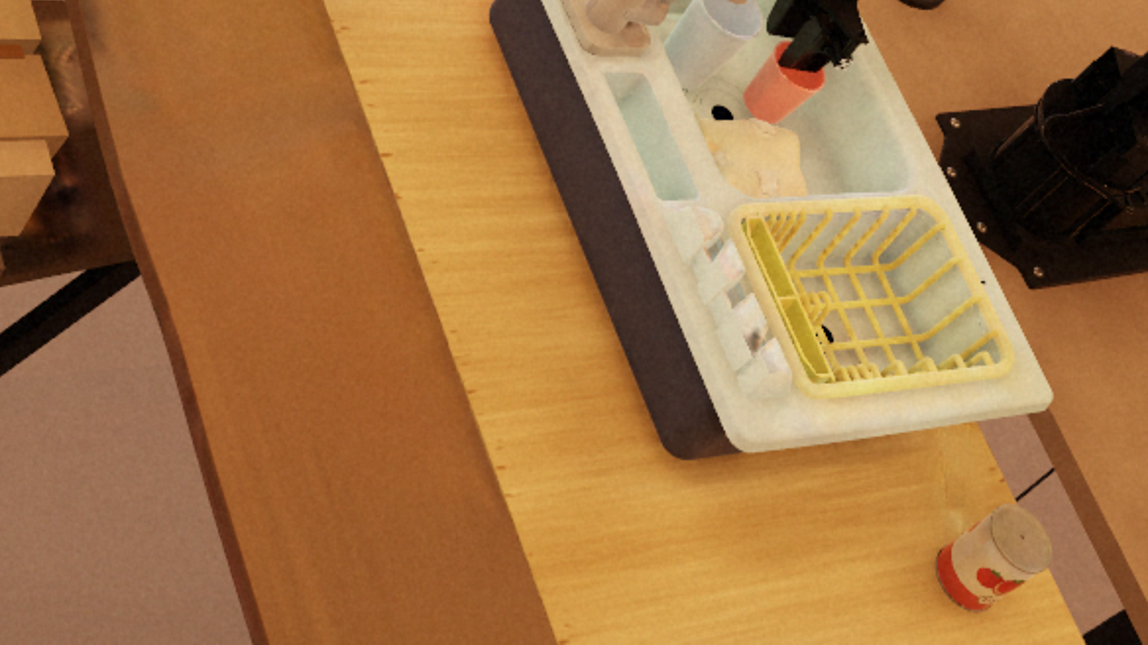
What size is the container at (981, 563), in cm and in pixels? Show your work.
Physical span ≈ 7.3 cm
Edges: (945, 593), (1041, 524)
Span in pixels = √((1041 - 945)² + (593 - 524)²) = 118 px
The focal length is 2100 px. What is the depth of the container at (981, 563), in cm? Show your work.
Distance from the camera = focal length · physical span / span in pixels = 2100 · 7.3 / 118 = 129.9 cm
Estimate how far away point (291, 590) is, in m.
0.98
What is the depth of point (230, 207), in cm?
110.1
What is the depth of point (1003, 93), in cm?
169.5
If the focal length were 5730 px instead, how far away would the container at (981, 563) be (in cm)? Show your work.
Distance from the camera = focal length · physical span / span in pixels = 5730 · 7.3 / 118 = 354.5 cm
